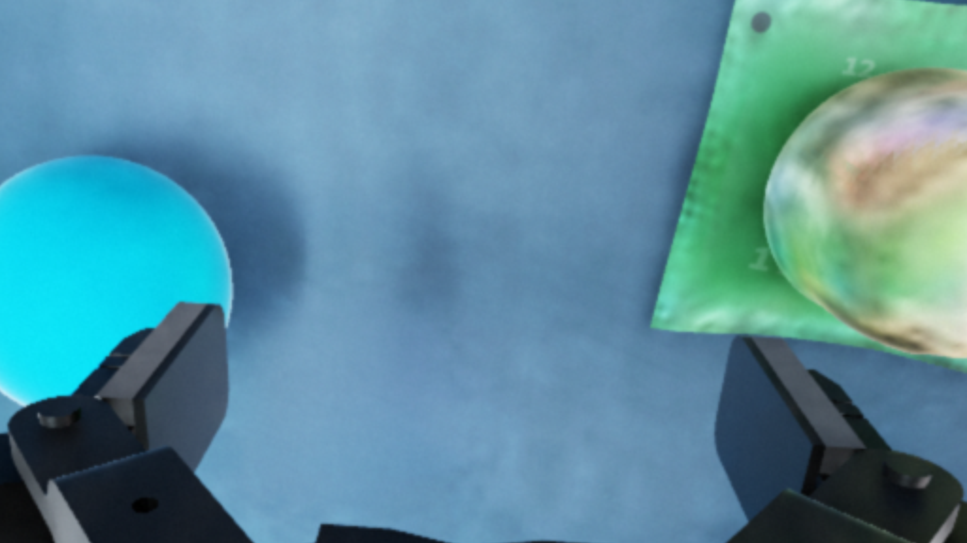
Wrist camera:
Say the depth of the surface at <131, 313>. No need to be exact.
18 centimetres
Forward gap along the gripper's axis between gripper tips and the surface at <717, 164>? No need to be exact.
8 centimetres
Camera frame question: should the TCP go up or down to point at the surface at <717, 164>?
up
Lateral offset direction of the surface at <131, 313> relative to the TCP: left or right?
left
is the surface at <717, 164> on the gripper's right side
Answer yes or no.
yes
